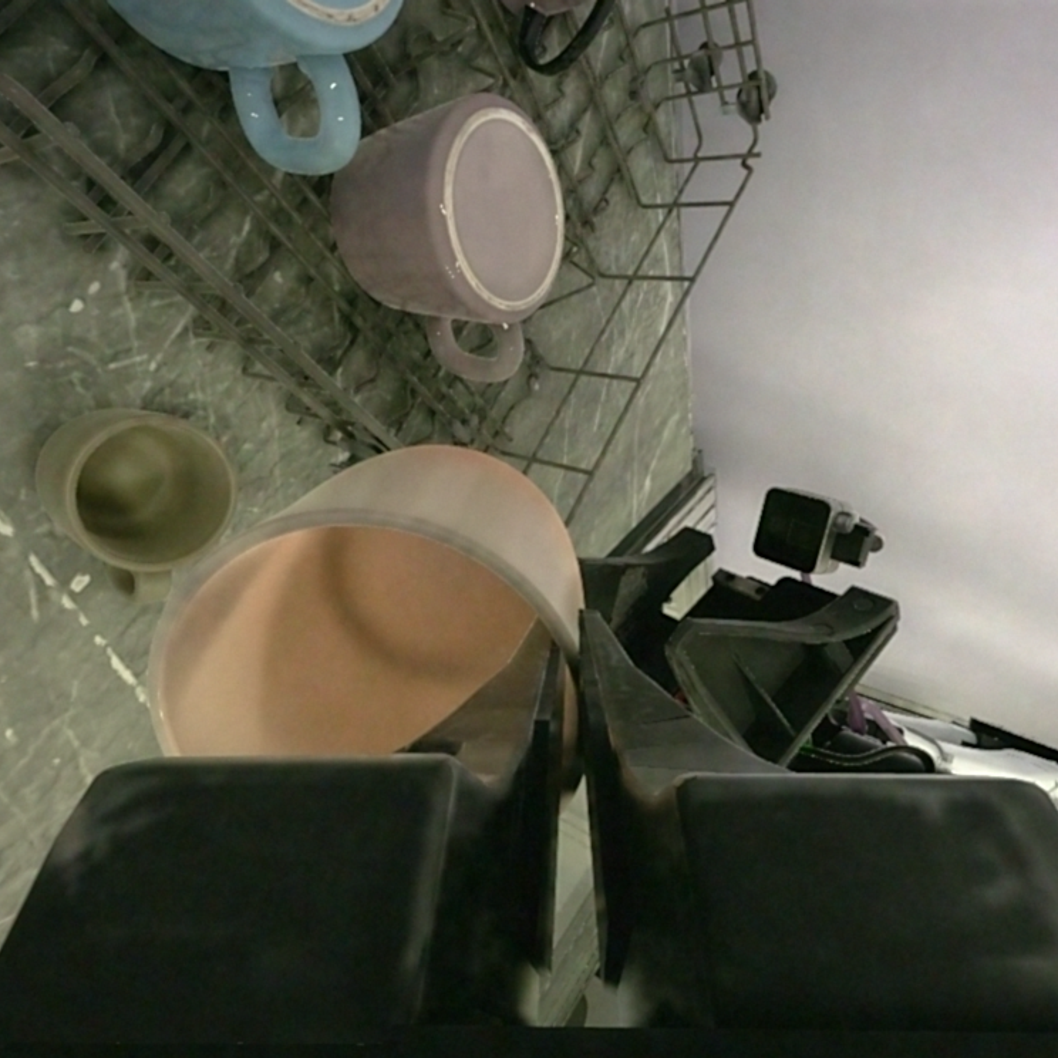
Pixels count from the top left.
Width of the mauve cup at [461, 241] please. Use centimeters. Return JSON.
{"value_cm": 11.9}
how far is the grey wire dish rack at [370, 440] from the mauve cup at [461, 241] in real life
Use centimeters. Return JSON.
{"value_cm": 10.4}
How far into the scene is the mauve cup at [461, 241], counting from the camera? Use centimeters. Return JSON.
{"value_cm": 29.8}
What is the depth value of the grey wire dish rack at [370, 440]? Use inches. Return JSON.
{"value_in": 11.9}
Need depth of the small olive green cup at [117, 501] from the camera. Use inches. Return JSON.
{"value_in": 11.4}
